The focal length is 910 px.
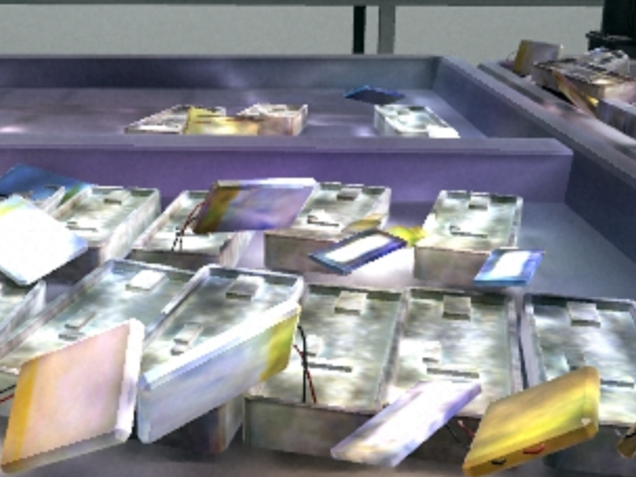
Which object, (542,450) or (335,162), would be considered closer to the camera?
(542,450)

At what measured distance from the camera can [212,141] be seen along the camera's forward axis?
331mm

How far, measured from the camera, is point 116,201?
0.28 m

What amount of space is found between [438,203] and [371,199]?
0.074 feet

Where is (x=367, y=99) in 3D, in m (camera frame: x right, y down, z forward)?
(0.020, -0.056, 0.369)

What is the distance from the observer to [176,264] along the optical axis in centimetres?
23.7

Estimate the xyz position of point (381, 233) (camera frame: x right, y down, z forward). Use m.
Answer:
(0.016, -0.002, 0.241)

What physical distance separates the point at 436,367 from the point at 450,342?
15 millimetres

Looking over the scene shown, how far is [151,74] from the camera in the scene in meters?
0.54

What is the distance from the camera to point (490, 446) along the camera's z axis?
0.14 m

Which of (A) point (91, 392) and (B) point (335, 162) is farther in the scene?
(B) point (335, 162)

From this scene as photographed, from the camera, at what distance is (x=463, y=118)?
1.536ft

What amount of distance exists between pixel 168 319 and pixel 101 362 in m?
0.05

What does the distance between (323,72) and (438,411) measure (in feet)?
1.37

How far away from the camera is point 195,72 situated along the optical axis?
541mm

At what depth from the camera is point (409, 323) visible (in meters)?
0.20

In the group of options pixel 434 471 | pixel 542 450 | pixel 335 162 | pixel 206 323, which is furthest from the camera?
pixel 335 162

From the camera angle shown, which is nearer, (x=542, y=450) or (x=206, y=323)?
(x=542, y=450)

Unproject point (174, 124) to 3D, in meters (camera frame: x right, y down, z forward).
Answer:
(-0.063, -0.050, 0.395)

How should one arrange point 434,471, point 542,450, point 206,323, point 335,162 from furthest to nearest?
1. point 335,162
2. point 206,323
3. point 434,471
4. point 542,450

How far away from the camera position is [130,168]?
1.052 feet

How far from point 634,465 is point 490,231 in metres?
0.11
